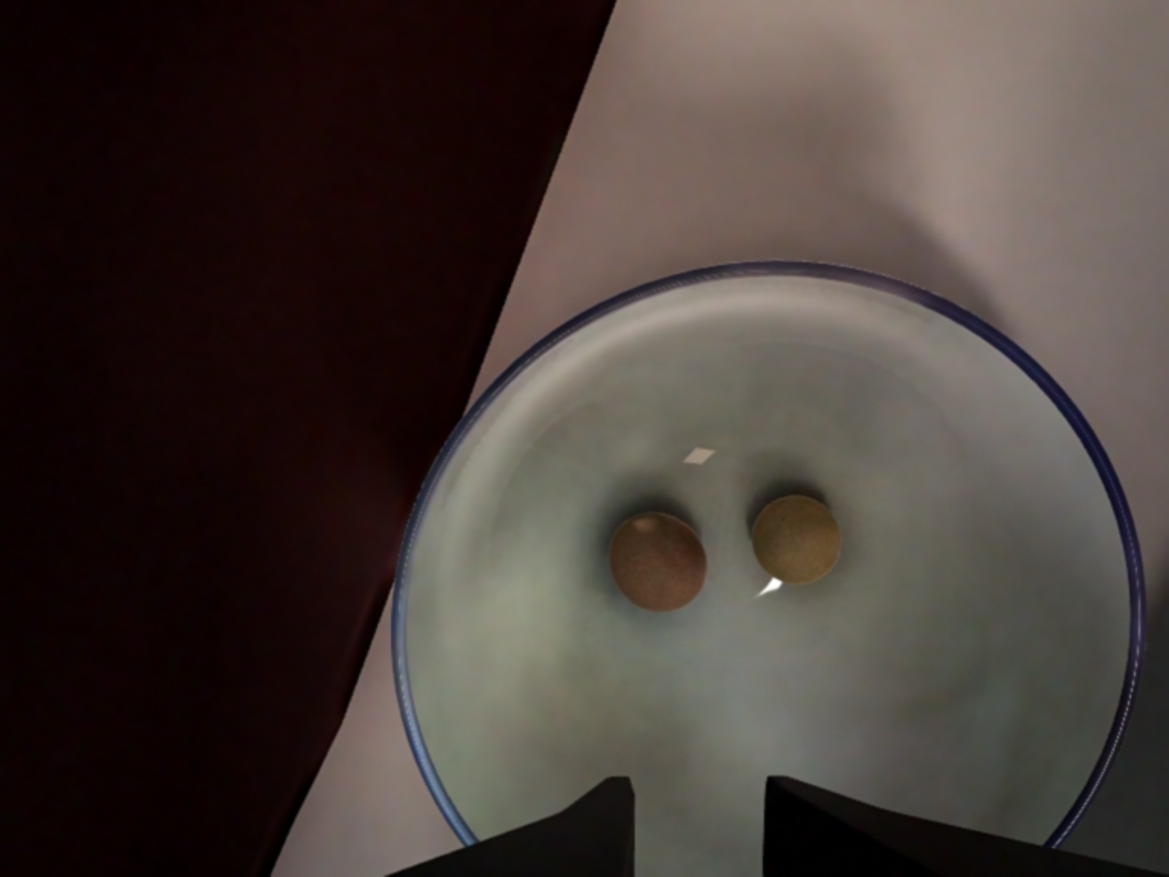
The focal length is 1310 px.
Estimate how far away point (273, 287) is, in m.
0.301
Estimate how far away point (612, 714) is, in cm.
29.4
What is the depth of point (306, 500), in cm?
30.9
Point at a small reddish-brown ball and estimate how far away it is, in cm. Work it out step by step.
Position in the image: (668, 558)
Endpoints: (621, 526), (693, 598)
Span in the image = √((693 - 621)² + (598 - 526)²) = 102 px
Real span ≈ 2.2 cm
Depth = focal length × real span / span in the image = 1310 × 2.2 / 102 = 28.3 cm
